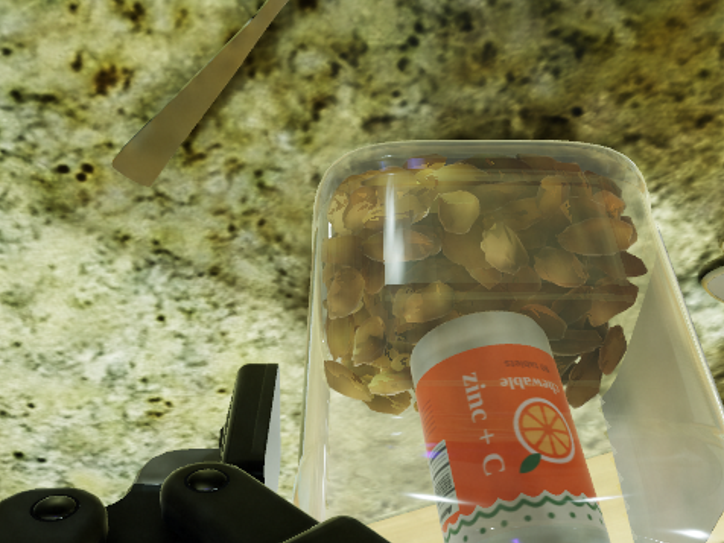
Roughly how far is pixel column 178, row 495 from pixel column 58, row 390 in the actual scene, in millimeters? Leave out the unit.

308

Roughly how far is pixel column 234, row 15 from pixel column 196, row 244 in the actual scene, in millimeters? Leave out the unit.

98

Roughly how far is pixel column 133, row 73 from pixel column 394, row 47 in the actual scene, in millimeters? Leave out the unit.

85

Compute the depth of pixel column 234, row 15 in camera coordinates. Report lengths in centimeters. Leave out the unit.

26.1

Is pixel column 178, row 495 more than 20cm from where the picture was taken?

no

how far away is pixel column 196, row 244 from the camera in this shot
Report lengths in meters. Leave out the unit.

0.327

